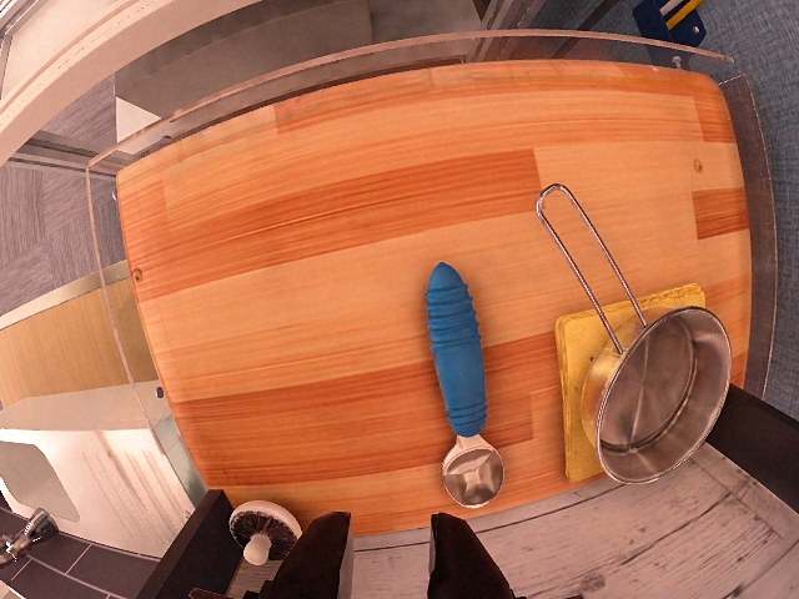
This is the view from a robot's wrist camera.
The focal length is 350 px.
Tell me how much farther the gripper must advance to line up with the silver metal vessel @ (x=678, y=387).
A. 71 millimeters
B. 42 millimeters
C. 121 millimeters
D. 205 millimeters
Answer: A
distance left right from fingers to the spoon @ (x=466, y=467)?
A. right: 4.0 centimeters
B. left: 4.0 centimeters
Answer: A
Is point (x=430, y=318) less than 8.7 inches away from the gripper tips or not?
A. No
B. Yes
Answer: B
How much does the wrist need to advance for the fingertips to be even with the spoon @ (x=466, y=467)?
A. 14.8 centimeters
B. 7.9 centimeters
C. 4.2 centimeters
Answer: B
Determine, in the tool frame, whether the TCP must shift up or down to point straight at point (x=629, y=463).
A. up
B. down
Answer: B
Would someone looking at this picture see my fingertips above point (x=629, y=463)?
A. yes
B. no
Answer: B
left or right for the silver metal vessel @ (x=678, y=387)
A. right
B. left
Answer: A
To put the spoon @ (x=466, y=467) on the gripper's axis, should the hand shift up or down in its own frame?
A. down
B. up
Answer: A
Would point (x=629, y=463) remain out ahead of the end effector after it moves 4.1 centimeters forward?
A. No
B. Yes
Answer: B
